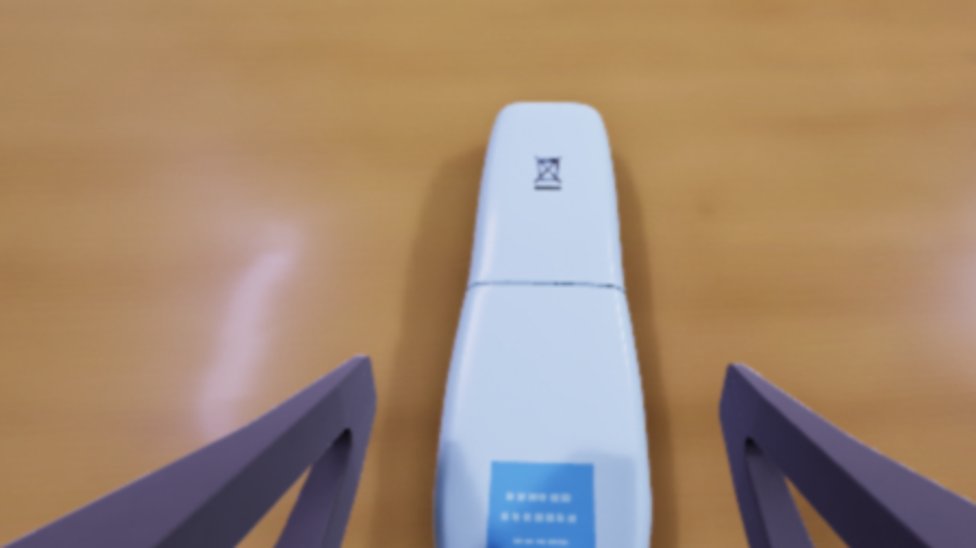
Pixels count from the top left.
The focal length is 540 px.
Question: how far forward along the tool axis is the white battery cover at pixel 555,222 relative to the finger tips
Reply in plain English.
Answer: Measured along the approach axis, the fingertips are short of the white battery cover by 5.0 cm.

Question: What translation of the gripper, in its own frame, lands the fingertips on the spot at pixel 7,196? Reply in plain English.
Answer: The move that takes the tool tip to the spot at pixel 7,196, in its own frame, is 19.2 cm to the left, 0.6 cm up and 8.1 cm forward.

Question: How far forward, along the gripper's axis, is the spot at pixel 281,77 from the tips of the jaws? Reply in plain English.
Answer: For the fingertips to be even with the spot at pixel 281,77, the arm must advance 13.4 cm.

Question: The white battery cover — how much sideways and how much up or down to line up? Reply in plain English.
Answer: To center the white battery cover on the tool axis, the gripper moves 0.2 cm to the right and 1.4 cm up.

